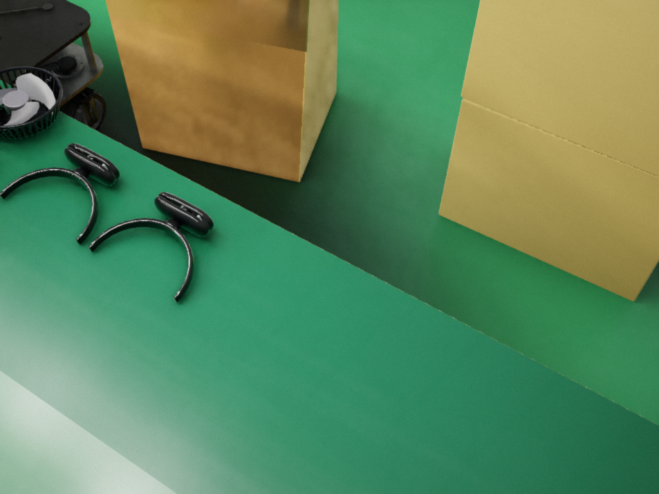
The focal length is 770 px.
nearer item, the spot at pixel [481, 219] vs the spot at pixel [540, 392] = the spot at pixel [540, 392]
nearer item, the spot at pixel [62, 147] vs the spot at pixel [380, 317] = the spot at pixel [380, 317]
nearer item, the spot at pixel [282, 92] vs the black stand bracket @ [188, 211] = the black stand bracket @ [188, 211]
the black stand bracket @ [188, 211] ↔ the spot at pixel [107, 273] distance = 141 mm
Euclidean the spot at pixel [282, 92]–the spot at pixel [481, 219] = 626 mm
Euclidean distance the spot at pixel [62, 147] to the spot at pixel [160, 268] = 303 mm
